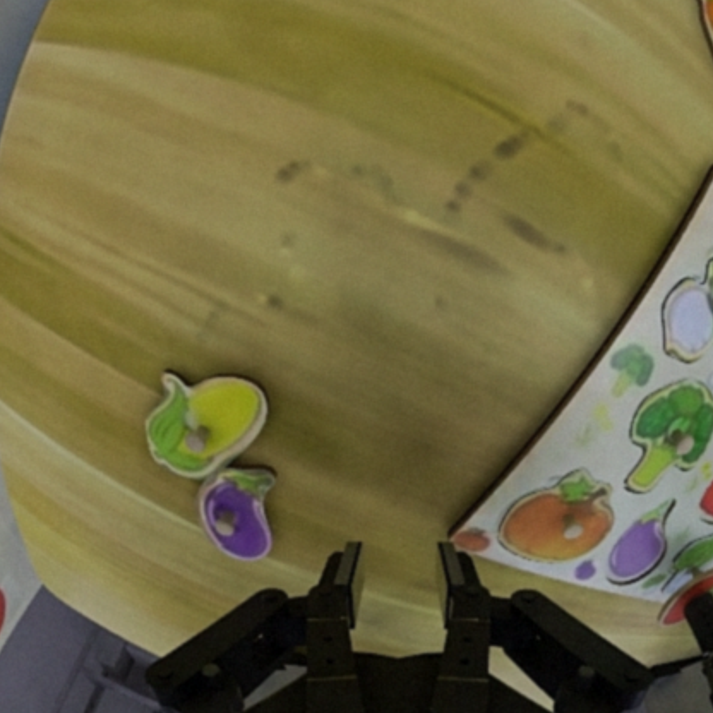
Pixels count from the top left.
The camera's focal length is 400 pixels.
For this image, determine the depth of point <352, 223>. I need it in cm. 13.8 cm
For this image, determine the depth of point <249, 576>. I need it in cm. 22.7 cm
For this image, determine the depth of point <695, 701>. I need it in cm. 20.8 cm
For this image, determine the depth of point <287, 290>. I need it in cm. 15.1 cm
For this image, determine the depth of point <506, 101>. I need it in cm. 11.3 cm
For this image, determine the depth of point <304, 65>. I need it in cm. 11.7 cm
